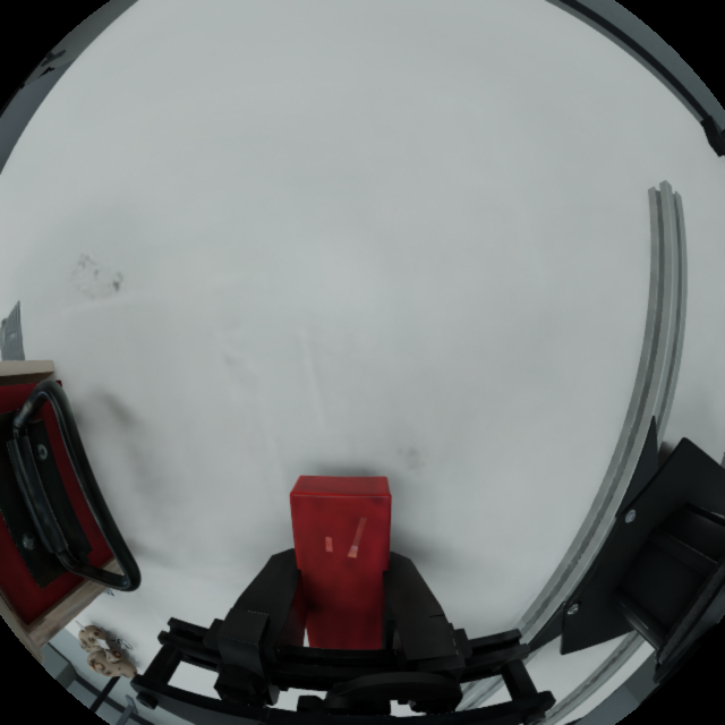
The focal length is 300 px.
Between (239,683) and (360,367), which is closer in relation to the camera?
(239,683)

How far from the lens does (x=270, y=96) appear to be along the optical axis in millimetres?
118

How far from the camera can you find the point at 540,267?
123 mm

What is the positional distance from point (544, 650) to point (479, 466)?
20.3 centimetres

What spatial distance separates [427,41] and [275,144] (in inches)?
5.40

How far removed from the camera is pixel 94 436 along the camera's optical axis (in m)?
0.12

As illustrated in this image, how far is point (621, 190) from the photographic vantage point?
4.82 inches

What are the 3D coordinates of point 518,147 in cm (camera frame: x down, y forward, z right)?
(-11.6, 12.1, 8.4)

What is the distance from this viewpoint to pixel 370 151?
4.73 inches

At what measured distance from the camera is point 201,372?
122 mm

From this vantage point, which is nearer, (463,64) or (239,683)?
(239,683)

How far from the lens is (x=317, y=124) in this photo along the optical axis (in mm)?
119

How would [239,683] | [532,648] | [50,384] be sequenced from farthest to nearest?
[532,648], [50,384], [239,683]

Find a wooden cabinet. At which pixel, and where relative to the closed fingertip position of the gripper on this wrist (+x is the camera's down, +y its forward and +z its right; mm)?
[103,588], offset (50, 0, -139)

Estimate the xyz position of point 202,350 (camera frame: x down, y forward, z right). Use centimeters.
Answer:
(-0.5, 12.1, -7.1)

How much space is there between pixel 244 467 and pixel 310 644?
0.08 metres

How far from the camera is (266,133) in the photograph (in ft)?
0.39

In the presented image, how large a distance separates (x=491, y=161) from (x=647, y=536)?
232mm
